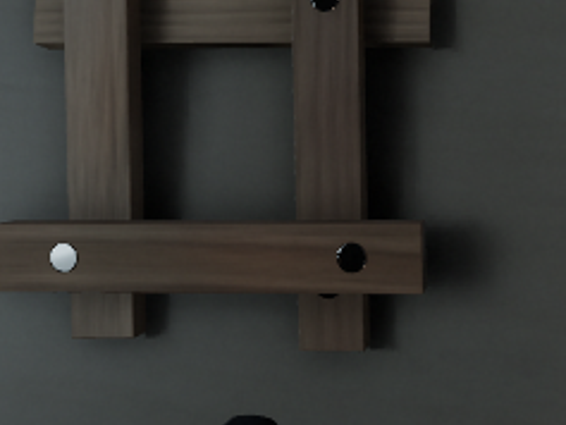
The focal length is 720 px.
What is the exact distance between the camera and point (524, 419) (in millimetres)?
183

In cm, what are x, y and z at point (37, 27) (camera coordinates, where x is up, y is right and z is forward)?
(5.1, -6.4, 21.6)

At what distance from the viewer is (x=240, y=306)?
206mm

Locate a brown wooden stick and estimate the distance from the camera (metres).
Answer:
(218, 254), 0.190 metres

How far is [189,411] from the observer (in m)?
0.21

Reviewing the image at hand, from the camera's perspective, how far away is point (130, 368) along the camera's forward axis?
21.6 centimetres

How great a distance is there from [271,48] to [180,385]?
3.75 inches

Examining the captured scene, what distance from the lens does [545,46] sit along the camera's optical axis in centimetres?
18.0

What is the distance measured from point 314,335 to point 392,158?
51 millimetres

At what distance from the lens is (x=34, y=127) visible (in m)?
0.23

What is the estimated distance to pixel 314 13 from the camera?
0.18 metres

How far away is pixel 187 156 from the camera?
211mm

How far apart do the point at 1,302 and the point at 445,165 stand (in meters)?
0.13

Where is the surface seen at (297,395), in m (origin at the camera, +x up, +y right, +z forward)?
(-0.049, 0.005, 0.202)
